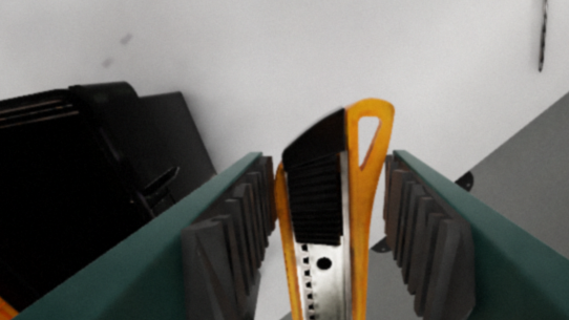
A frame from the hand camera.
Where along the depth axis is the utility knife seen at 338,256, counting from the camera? It's roughly 3.0 in from the lens.
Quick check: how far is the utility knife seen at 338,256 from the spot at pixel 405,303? The distance is about 75.3 in.
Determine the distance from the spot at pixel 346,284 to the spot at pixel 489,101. It comes to 14.3 in.
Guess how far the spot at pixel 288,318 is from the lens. 62.5 in or so.
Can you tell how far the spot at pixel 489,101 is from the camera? It's about 11.1 in away.
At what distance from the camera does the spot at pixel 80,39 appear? About 12.7 in from the camera.
